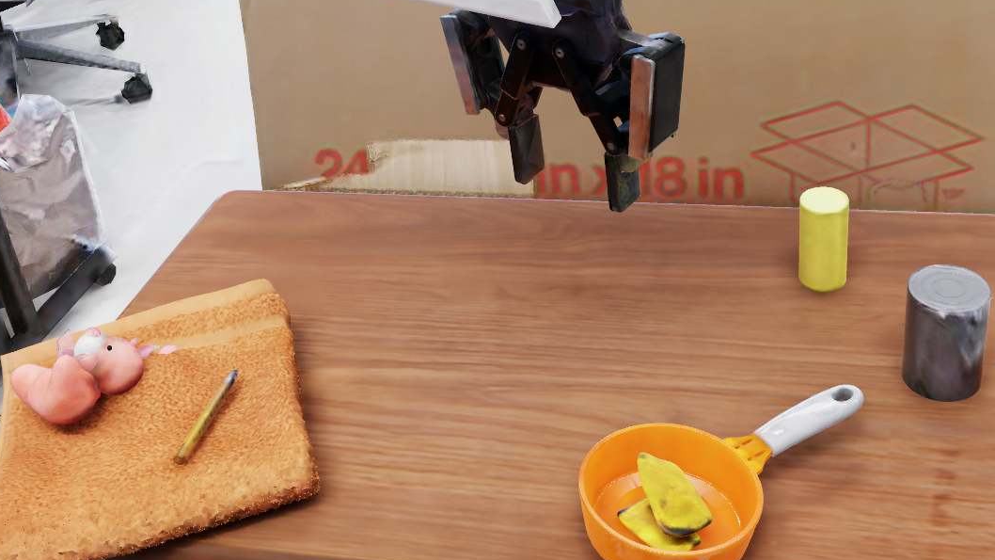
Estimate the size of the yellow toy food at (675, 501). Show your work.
Actual span ≈ 4.4 cm
Edges: (653, 456), (692, 534)
Apparent span = √((692 - 653)² + (534 - 456)²) = 87 px
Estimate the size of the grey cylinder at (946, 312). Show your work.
Actual span ≈ 7.5 cm
Edges: (941, 401), (950, 265)
Apparent span = √((950 - 941)² + (401 - 265)²) = 136 px
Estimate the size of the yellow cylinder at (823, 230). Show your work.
Actual span ≈ 6.6 cm
Edges: (823, 291), (824, 187)
Apparent span = √((824 - 823)² + (291 - 187)²) = 104 px
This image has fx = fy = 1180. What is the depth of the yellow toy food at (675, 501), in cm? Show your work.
Distance from the camera = focal length × actual span / apparent span = 1180 × 4.4 / 87 = 59.7 cm
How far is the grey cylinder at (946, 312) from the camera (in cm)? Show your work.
Distance from the camera = focal length × actual span / apparent span = 1180 × 7.5 / 136 = 65.1 cm
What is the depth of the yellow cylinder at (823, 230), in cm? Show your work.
Distance from the camera = focal length × actual span / apparent span = 1180 × 6.6 / 104 = 74.9 cm
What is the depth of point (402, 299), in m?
0.776
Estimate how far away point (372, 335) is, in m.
0.745
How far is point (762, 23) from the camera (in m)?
0.829
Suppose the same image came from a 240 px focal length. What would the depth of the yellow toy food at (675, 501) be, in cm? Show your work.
Distance from the camera = focal length × actual span / apparent span = 240 × 4.4 / 87 = 12.1 cm
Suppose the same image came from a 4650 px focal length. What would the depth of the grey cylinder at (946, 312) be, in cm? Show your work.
Distance from the camera = focal length × actual span / apparent span = 4650 × 7.5 / 136 = 256.4 cm
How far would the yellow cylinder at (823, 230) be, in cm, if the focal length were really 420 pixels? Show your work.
Distance from the camera = focal length × actual span / apparent span = 420 × 6.6 / 104 = 26.7 cm
